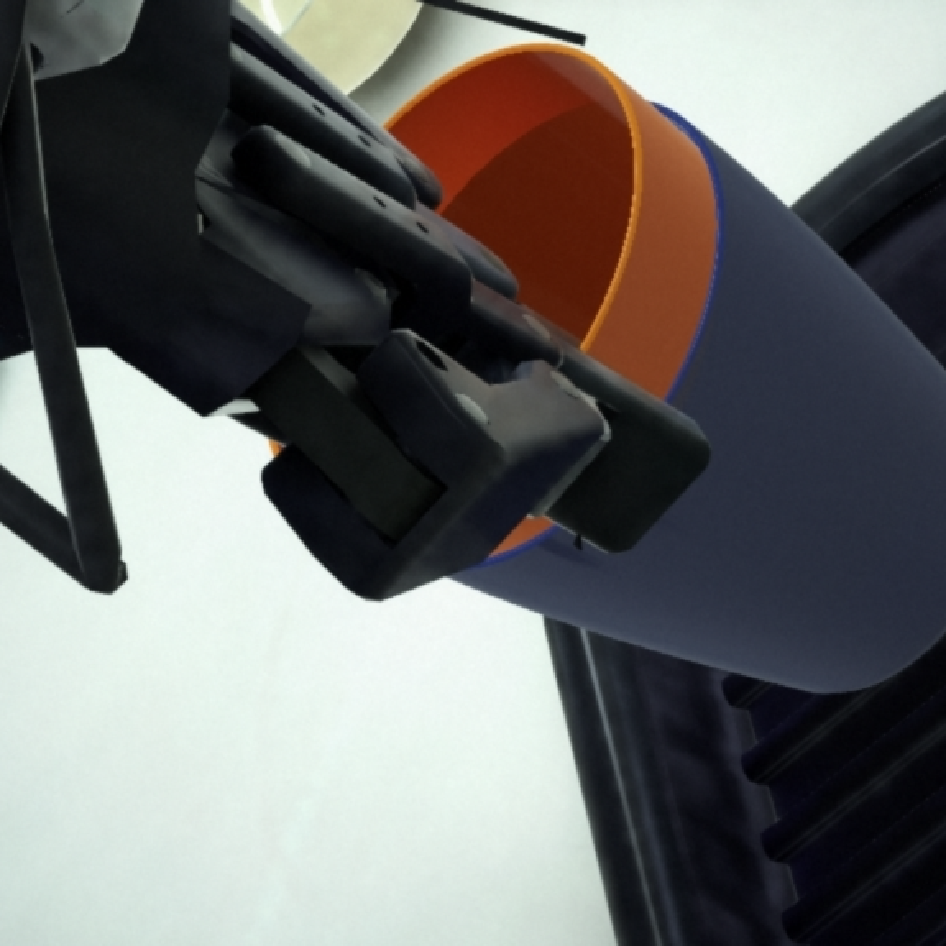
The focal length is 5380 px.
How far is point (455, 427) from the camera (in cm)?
66.9
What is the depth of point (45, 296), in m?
0.583
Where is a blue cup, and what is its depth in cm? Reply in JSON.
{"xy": [820, 486], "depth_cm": 79.2}
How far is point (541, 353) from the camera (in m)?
0.732
